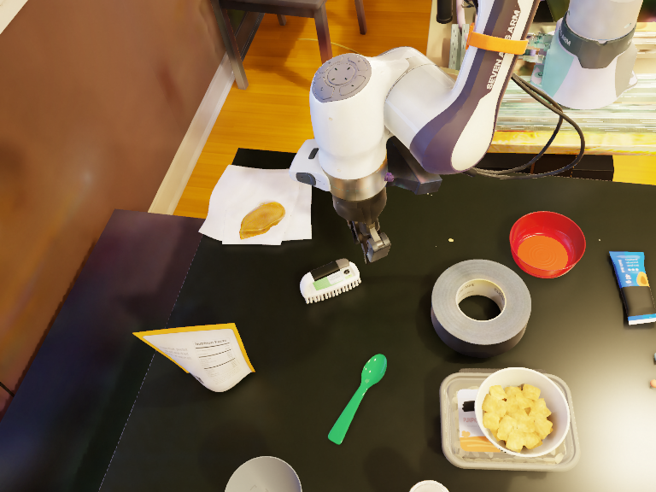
> does the camera sit more than 200 cm from the green plastic spoon at x=376, y=364
(yes/no)
no
> Estimate the distance between the camera and the grey tape roll at x=512, y=330. I need it in cm.
92.3 cm
> The wrapper packet at x=636, y=290 — depth in cm?
97.2 cm
> What is the distance between the camera and the napkins at x=249, y=183 in cm?
121.9 cm
